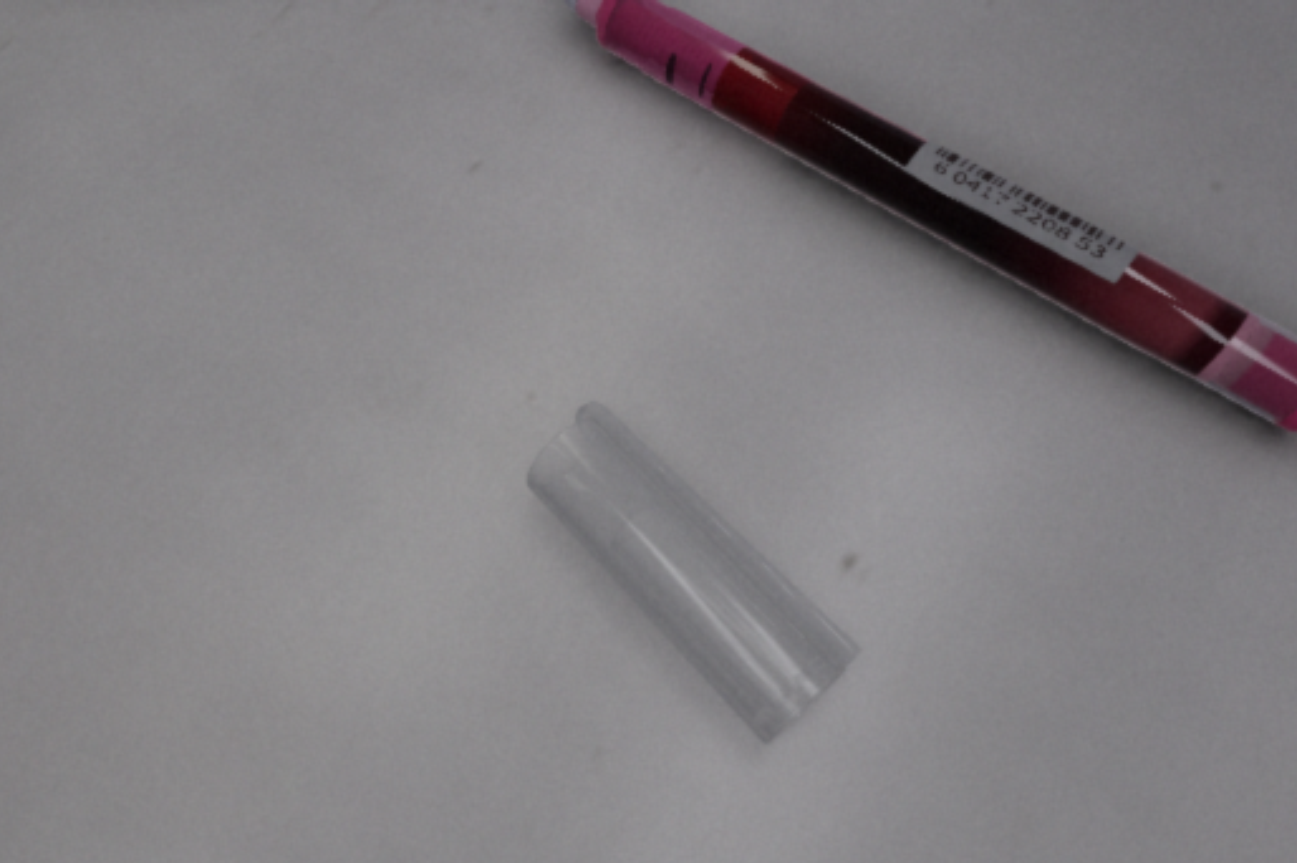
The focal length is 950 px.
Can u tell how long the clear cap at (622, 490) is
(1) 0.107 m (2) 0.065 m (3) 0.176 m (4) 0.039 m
(4) 0.039 m
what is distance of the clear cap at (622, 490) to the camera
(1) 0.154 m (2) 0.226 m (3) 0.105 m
(3) 0.105 m
